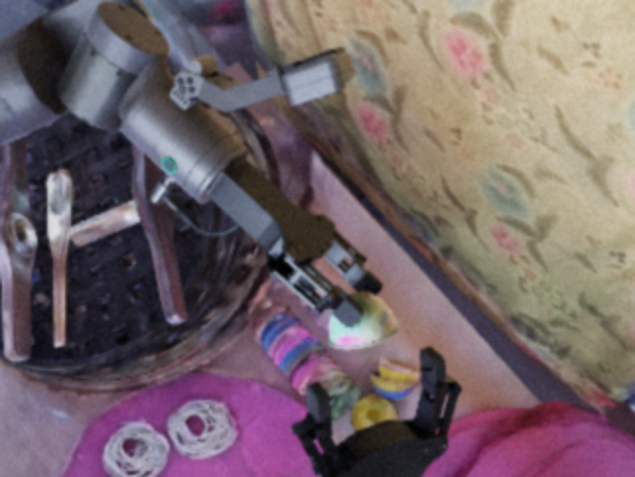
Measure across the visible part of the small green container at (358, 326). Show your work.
Physical span ≈ 5.3 cm
Edge pixels: (337, 348), (384, 301)
Span in pixels = sqrt((384 - 337)^2 + (348 - 301)^2) = 66 px
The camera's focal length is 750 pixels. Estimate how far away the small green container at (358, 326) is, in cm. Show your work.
Depth = focal length * physical span / span in pixels = 750 * 5.3 / 66 = 60.2 cm
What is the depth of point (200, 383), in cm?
96.2
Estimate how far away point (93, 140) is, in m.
0.97
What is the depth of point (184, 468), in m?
0.93
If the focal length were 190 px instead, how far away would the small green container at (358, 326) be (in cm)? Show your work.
Depth = focal length * physical span / span in pixels = 190 * 5.3 / 66 = 15.3 cm
